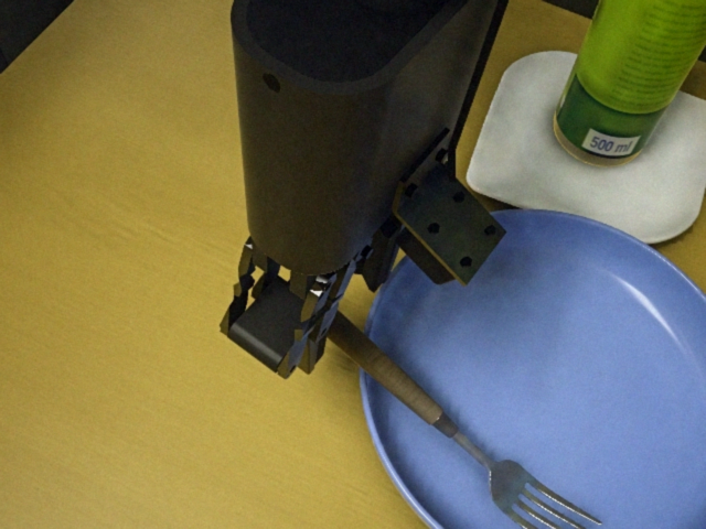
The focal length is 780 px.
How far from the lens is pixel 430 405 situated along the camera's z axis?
388mm

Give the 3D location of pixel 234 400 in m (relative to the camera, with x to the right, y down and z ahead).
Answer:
(-0.064, 0.073, 0.419)

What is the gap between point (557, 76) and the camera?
1.778 ft

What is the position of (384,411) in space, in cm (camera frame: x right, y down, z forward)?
(1.7, 7.8, 41.3)

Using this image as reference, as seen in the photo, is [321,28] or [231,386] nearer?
[321,28]

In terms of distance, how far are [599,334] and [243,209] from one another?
8.84 inches

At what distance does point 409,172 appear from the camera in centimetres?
24.3

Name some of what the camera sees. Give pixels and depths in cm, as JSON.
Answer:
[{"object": "fork", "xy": [341, 332], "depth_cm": 38.4}]

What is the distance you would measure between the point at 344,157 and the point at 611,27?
11.41 inches

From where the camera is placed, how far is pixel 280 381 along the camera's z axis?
1.399 ft

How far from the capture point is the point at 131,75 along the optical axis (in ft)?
1.73

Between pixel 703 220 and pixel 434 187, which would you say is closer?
pixel 434 187

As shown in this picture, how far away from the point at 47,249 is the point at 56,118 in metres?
0.10

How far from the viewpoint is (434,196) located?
0.863ft

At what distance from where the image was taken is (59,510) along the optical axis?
0.38 metres

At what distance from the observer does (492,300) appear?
0.46 m

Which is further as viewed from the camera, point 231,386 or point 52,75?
point 52,75

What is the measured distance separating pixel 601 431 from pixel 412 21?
11.86 inches
